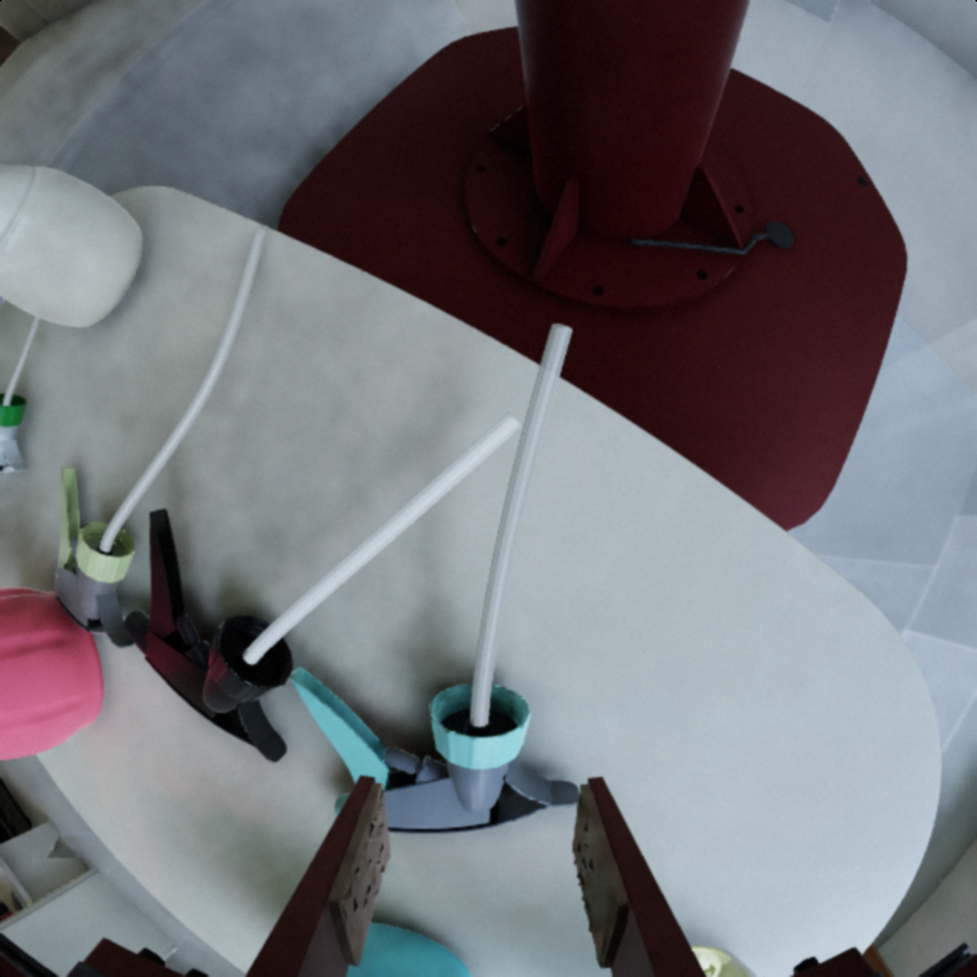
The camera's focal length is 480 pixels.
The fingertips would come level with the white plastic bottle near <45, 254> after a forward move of 5 cm.
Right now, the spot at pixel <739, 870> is 15 cm from the gripper tips.
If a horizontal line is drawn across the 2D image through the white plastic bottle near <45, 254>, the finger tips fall below it.
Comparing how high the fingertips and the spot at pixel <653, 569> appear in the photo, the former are lower.
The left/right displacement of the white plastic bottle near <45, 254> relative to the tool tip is 21 cm to the left.
